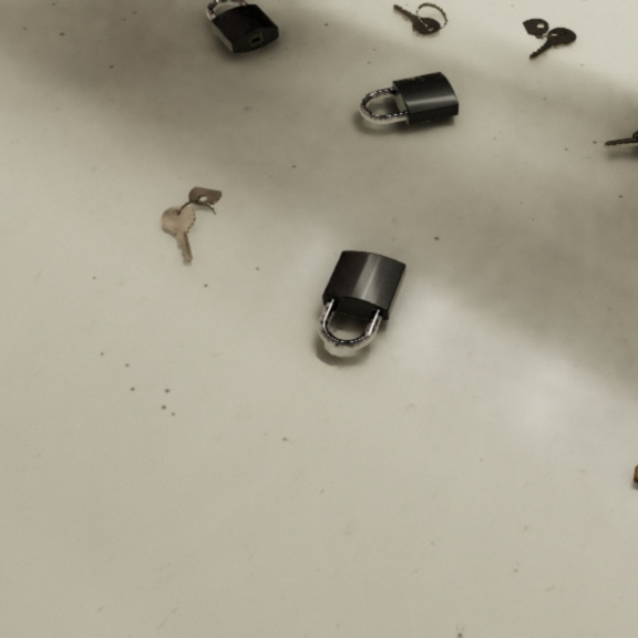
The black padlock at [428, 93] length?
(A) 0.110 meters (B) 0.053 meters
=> (B) 0.053 meters
